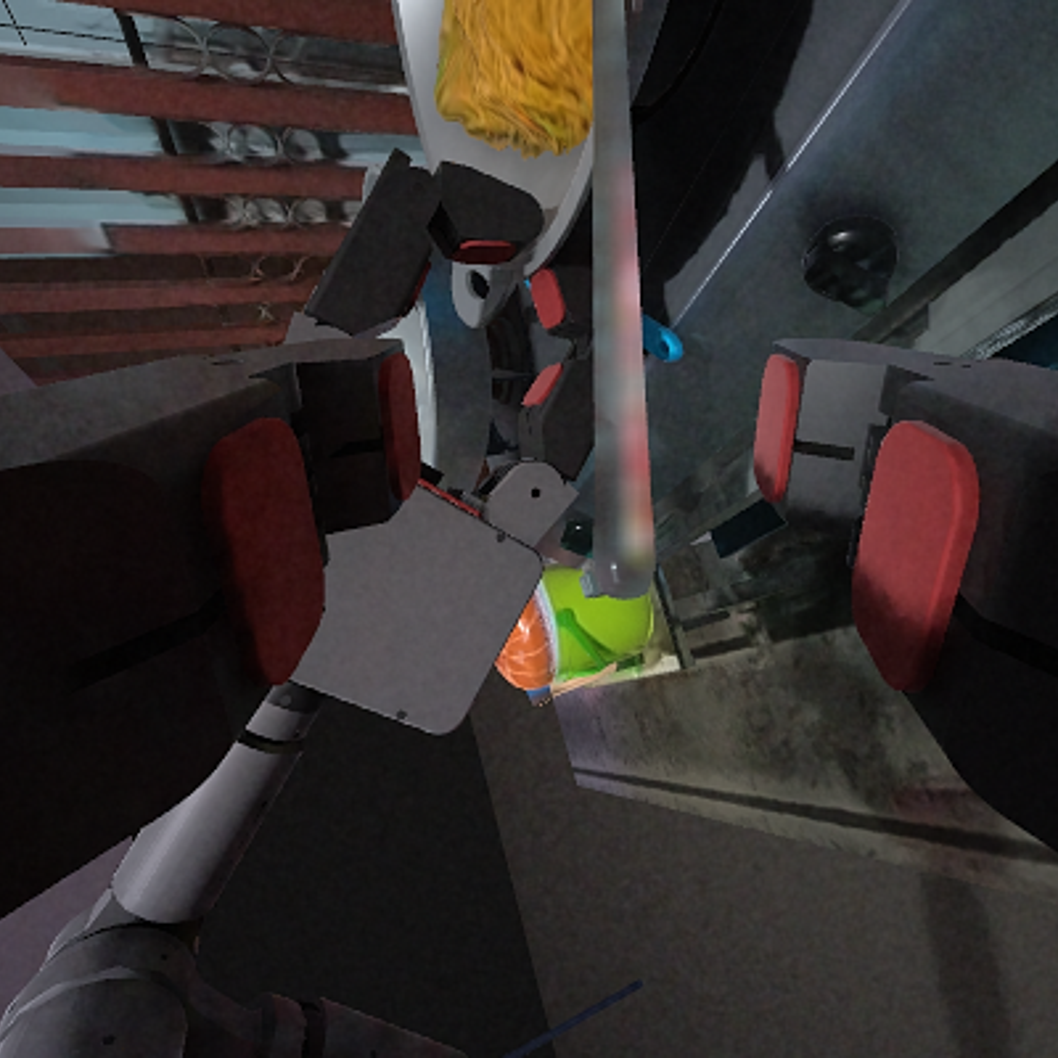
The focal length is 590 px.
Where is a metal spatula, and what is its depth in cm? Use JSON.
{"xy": [614, 234], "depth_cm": 16.1}
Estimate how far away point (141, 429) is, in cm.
6.2
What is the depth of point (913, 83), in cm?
23.8
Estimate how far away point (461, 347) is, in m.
0.52
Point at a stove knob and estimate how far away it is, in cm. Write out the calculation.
Position in the image: (858, 273)
Edges: (804, 250), (893, 272)
Apparent size = √((893 − 804)² + (272 − 250)²) = 92 px
Actual size ≈ 4.5 cm
Distance from the camera = focal length × actual size ÷ apparent size = 590 × 4.5 ÷ 92 = 28.9 cm
